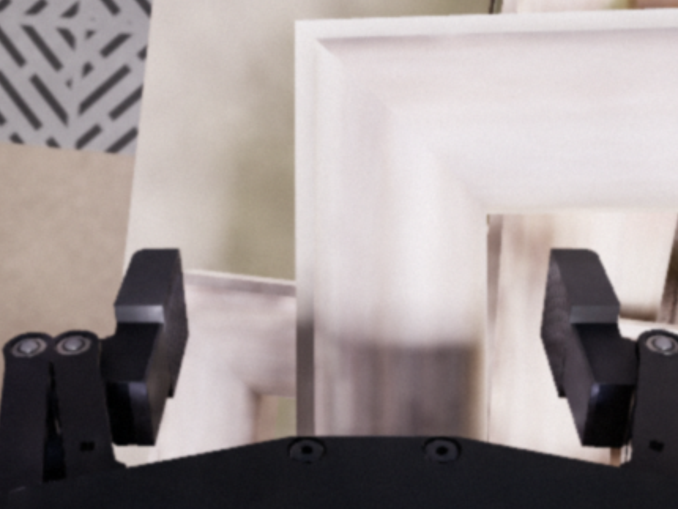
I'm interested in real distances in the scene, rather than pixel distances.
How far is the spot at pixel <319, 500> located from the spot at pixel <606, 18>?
Looks like 10.4 cm.
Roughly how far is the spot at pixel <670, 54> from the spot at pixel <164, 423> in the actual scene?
It comes to 19.5 cm.
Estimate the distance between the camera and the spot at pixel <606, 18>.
I'd say 16.9 cm.
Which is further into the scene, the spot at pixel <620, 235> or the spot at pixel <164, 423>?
The spot at pixel <164, 423> is deeper.
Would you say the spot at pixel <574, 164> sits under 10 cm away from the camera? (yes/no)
No
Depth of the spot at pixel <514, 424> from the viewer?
24.2 cm, roughly.
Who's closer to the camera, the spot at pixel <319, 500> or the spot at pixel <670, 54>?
The nearer one is the spot at pixel <319, 500>.
